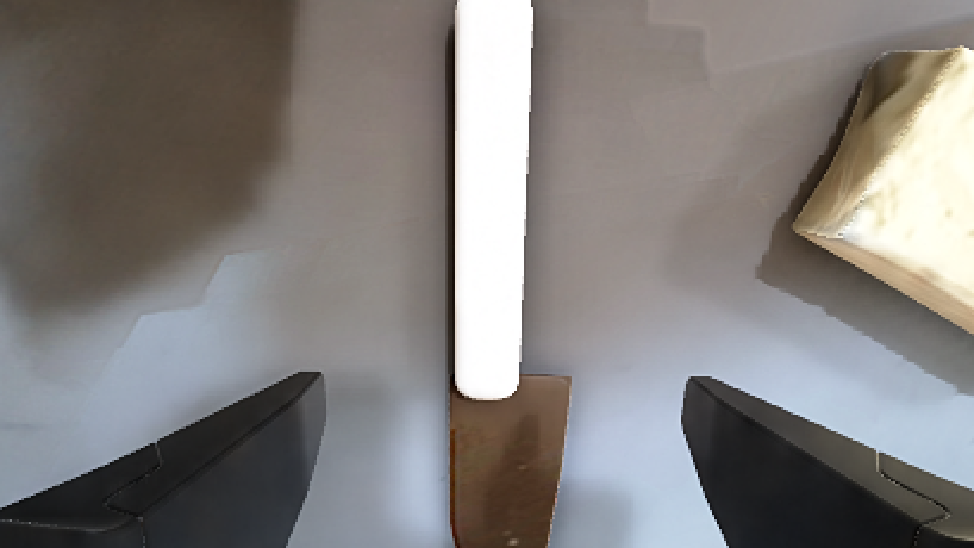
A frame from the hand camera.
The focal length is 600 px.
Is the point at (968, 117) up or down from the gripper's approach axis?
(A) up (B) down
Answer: A
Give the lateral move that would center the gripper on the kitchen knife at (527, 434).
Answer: Right 0.011 m
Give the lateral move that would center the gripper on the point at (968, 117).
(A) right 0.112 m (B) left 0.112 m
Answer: A
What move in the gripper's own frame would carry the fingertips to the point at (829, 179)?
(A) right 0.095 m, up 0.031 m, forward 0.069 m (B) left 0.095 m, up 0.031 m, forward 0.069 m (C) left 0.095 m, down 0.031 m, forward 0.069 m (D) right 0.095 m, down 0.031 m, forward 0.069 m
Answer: A
